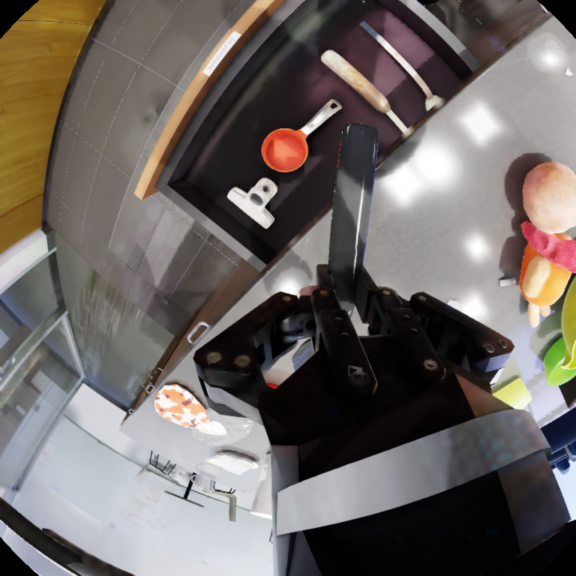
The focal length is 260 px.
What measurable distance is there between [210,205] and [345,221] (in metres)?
0.332

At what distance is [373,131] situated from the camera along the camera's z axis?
0.104 metres

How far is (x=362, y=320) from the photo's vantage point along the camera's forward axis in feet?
0.471

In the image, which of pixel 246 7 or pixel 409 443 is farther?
pixel 246 7

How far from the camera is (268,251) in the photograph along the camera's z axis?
441mm

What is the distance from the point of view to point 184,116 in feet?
0.911

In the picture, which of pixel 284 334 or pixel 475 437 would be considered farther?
pixel 284 334

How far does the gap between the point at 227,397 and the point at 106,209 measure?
1852mm

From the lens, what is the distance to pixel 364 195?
0.126 m

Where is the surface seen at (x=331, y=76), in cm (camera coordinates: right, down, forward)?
(5.9, -29.1, 27.5)

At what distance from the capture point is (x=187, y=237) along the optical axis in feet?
4.638

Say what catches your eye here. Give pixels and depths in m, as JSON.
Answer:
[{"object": "wooden-handled turner", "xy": [366, 88], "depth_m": 0.260}, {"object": "small red measuring cup", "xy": [293, 148], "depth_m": 0.342}]

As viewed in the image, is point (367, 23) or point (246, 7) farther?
point (246, 7)

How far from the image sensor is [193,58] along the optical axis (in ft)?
2.727

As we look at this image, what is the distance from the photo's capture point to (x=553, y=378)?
310 millimetres

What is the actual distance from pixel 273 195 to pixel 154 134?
1175 mm

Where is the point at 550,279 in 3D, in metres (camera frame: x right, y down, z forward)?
(0.295, -0.010, 0.189)

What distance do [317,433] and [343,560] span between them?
0.035 m
